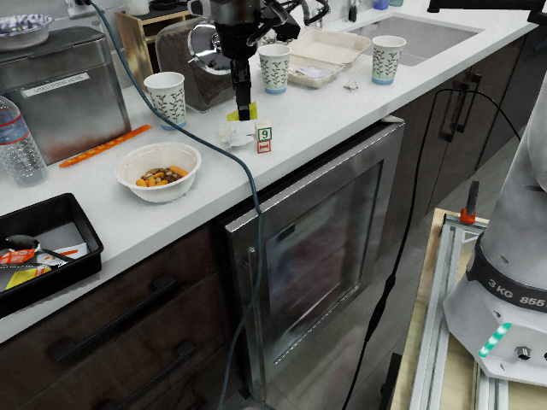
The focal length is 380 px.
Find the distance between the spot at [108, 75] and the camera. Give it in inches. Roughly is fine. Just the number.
32
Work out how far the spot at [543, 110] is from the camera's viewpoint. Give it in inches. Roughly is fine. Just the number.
13
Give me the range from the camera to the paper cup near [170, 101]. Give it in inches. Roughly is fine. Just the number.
34
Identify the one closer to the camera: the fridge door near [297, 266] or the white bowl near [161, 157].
white bowl
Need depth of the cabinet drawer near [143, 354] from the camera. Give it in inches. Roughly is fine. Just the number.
31
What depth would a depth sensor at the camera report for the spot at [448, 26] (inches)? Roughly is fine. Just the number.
62
